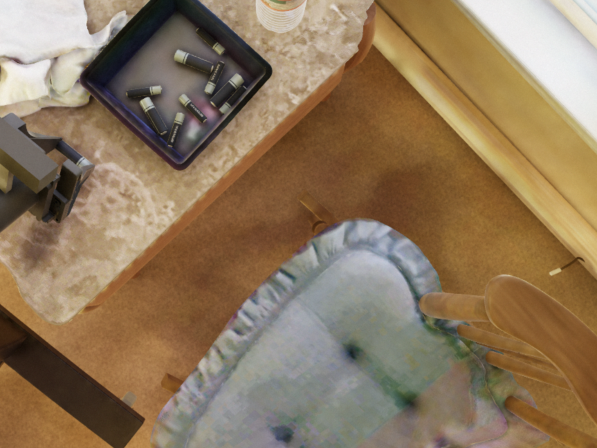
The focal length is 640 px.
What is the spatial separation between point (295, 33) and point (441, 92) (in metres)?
0.573

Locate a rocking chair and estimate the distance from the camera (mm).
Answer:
(584,367), 729 mm

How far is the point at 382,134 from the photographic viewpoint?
1414 mm

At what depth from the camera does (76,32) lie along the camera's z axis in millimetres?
760

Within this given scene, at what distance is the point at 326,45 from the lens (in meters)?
0.828

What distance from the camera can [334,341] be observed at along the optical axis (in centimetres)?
93.7

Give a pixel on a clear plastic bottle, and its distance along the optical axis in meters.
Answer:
(287, 10), 0.727 meters

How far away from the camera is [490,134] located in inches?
50.46

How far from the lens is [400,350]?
36.86 inches

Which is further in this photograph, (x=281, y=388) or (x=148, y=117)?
(x=281, y=388)

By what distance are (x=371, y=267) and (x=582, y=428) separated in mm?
815

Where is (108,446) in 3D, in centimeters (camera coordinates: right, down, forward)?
(-40.1, 47.1, 137.1)

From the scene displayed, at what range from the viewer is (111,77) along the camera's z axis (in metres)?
0.798

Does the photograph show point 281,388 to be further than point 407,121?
No

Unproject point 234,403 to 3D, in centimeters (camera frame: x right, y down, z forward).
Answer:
(-9.1, 25.4, 92.2)

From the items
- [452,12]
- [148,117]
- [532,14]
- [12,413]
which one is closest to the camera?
[148,117]

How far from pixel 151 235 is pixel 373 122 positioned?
73.6cm

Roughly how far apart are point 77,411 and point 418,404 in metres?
0.665

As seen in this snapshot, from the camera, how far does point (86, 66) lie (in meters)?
0.760
